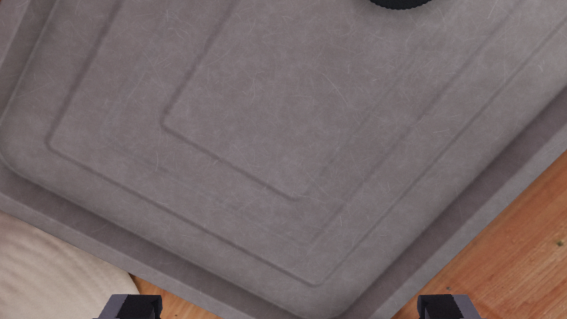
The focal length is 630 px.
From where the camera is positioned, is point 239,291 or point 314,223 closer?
point 314,223

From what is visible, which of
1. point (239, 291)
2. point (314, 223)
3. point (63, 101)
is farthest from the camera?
point (239, 291)

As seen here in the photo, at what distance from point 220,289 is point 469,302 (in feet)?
0.690

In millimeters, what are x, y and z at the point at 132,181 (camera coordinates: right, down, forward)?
(-81, 12, 338)

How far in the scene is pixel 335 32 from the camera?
0.950ft

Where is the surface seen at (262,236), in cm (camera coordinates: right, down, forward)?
(-1.2, 4.3, 35.4)

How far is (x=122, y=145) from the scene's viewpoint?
328 millimetres

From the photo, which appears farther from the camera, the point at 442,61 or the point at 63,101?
the point at 63,101

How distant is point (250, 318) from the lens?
37.4 centimetres

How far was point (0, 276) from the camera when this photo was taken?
0.345m

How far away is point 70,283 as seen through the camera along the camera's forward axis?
0.356 m

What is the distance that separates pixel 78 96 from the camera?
313 mm

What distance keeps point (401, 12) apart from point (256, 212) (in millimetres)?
133

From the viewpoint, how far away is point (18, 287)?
348mm

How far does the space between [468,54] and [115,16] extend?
16.6 centimetres

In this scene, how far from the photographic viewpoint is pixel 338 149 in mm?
322

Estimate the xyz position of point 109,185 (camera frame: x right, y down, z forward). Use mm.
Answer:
(-94, 14, 342)

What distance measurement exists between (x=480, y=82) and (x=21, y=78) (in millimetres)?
224

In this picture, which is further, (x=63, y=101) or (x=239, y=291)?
(x=239, y=291)

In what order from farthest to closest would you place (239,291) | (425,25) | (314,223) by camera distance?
(239,291), (314,223), (425,25)

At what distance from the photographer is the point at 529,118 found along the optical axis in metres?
0.309

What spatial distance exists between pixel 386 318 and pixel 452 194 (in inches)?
3.44

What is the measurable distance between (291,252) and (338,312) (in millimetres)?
55
